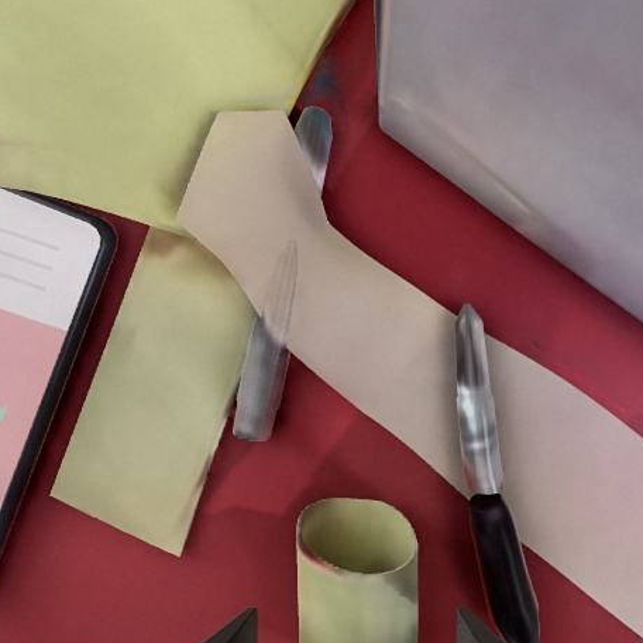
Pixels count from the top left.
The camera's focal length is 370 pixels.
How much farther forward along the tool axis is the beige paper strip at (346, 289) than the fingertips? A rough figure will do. 2cm.
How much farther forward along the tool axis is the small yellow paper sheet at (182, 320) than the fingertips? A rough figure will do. 2cm.
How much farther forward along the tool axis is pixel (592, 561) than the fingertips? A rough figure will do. 2cm.
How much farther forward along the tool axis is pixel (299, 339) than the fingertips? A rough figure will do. 2cm.
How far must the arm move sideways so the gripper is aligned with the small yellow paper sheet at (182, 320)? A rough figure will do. 6cm left.
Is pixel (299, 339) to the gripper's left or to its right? Left.
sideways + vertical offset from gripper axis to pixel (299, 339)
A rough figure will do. 2cm left, then 8cm up.
